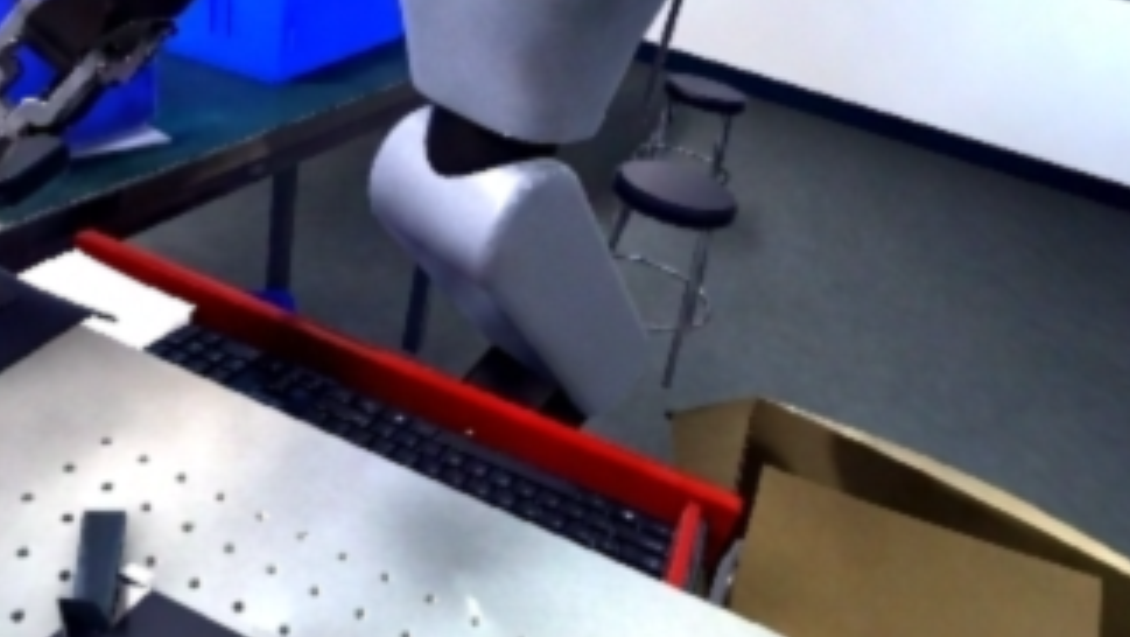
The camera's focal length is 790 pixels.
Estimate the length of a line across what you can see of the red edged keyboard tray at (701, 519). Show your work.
True size ~ 59.0 cm
Edge pixels: (84, 231), (720, 549)
Apparent size = sqrt((720 - 84)**2 + (549 - 231)**2) = 711 px
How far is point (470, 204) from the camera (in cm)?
68.1
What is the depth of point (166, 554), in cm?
38.1
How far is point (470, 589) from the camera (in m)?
0.402
